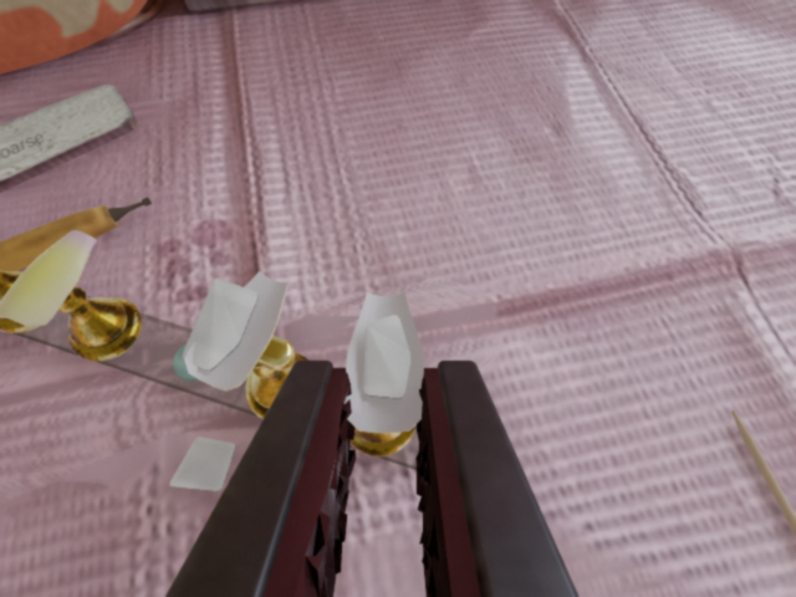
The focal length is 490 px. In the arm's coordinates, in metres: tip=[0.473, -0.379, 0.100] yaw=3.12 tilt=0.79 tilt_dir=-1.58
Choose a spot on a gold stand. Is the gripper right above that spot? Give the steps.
Gold stand: pixel (25, 300)
Going straight down, the gripper lands at: (389, 461)
Gap right in the image ≈ -0.063 m
Gap up in the image ≈ 0.022 m
Image right, in the arm's axes = (cos(yaw), sin(yaw)) = (cos(3.12), sin(3.12)) = (-1.000, 0.022)
Image up, in the arm's axes = (-sin(yaw), cos(yaw)) = (-0.022, -1.000)
Move = gap right × image right + gap up × image up = -0.063 × (-1.000, 0.022) + 0.022 × (-0.022, -1.000) = (0.063, -0.023) m
Goal = tip + move = (0.473, -0.379) + (0.063, -0.023) = (0.536, -0.402) m
Distance to move = √(0.063² + (-0.023)²) = 0.067 m
Lined up (within 0.02 m)? 0.067 ≥ 0.02, so no
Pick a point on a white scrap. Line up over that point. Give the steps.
White scrap: pixel (217, 458)
Going straight down, the gripper lands at: (389, 461)
Gap right in the image ≈ -0.035 m
Gap up in the image ≈ 0.000 m
Image right, in the arm's axes = (cos(yaw), sin(yaw)) = (cos(3.12), sin(3.12)) = (-1.000, 0.022)
Image up, in the arm's axes = (-sin(yaw), cos(yaw)) = (-0.022, -1.000)
Move = gap right × image right + gap up × image up = -0.035 × (-1.000, 0.022) + 0.000 × (-0.022, -1.000) = (0.035, -0.001) m
Goal = tip + move = (0.473, -0.379) + (0.035, -0.001) = (0.508, -0.380) m
Distance to move = √(0.035² + (-0.001)²) = 0.035 m
Lined up to begin with (within 0.02 m)? 0.035 ≥ 0.02, so no
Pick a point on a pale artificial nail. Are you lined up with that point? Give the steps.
Pale artificial nail: pixel (258, 345)
Going straight down, the gripper lands at: (389, 461)
Gap right in the image ≈ -0.020 m
Gap up in the image ≈ 0.013 m
Image right, in the arm's axes = (cos(yaw), sin(yaw)) = (cos(3.12), sin(3.12)) = (-1.000, 0.022)
Image up, in the arm's axes = (-sin(yaw), cos(yaw)) = (-0.022, -1.000)
Move = gap right × image right + gap up × image up = -0.020 × (-1.000, 0.022) + 0.013 × (-0.022, -1.000) = (0.020, -0.013) m
Goal = tip + move = (0.473, -0.379) + (0.020, -0.013) = (0.493, -0.392) m
Distance to move = √(0.020² + (-0.013)²) = 0.024 m
Lined up (within 0.02 m)? 0.024 ≥ 0.02, so no
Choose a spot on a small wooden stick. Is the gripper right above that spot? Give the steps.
Small wooden stick: pixel (766, 476)
Going straight down, the gripper lands at: (389, 461)
Gap right in the image ≈ 0.076 m
Gap up in the image ≈ -0.003 m
Image right, in the arm's axes = (cos(yaw), sin(yaw)) = (cos(3.12), sin(3.12)) = (-1.000, 0.022)
Image up, in the arm's axes = (-sin(yaw), cos(yaw)) = (-0.022, -1.000)
Move = gap right × image right + gap up × image up = 0.076 × (-1.000, 0.022) + (-0.003) × (-0.022, -1.000) = (-0.076, 0.005) m
Goal = tip + move = (0.473, -0.379) + (-0.076, 0.005) = (0.397, -0.374) m
Distance to move = √((-0.076)² + 0.005²) = 0.076 m
Lined up (within 0.02 m)? 0.076 ≥ 0.02, so no
